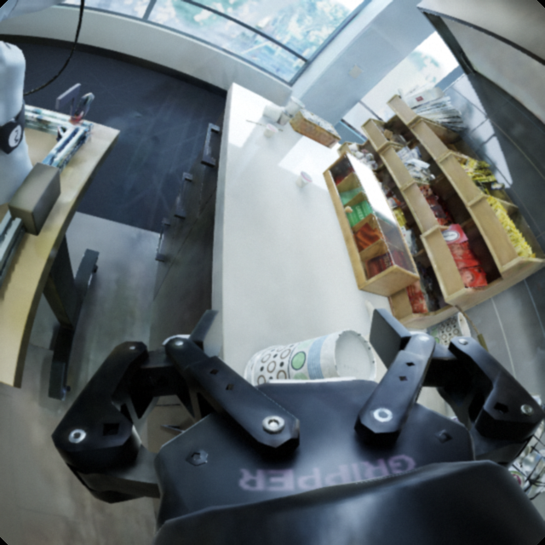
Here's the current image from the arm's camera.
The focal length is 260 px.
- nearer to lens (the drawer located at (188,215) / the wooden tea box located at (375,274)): the wooden tea box
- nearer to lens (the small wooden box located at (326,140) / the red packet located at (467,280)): the red packet
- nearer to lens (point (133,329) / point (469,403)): point (469,403)
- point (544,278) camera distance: 381mm
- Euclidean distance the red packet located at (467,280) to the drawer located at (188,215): 734mm
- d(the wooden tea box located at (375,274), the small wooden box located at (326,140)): 555mm
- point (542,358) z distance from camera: 345mm
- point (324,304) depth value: 429mm
